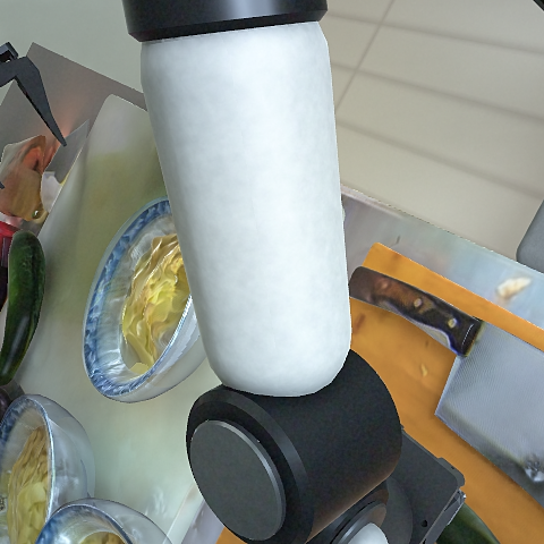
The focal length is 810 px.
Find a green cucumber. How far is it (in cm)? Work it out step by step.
Position in the image: (19, 313)
Endpoints: (7, 307), (40, 310)
Span in pixels = sqrt((40 - 7)^2 + (310 - 307)^2) = 33 px
Physical span: about 4.4 cm
Depth = focal length * physical span / span in pixels = 810 * 4.4 / 33 = 108.0 cm
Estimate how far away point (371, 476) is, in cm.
29.4
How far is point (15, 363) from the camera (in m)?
1.116
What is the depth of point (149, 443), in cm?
84.7
